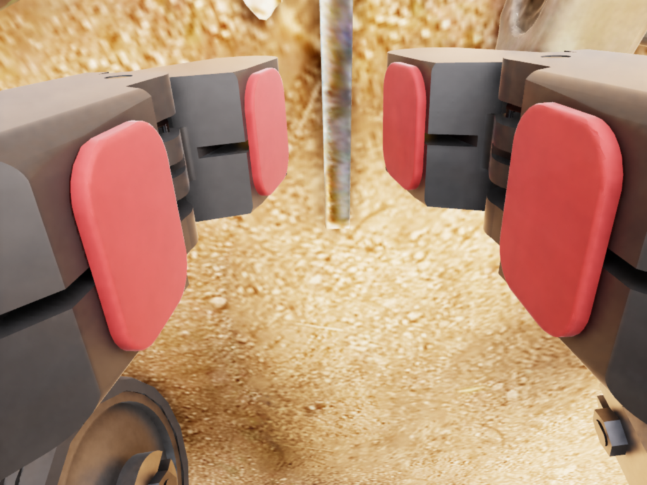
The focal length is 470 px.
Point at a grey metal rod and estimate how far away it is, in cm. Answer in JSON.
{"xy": [330, 15], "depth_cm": 15.9}
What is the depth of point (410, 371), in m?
0.31
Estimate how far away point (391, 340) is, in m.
0.29
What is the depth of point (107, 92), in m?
0.08
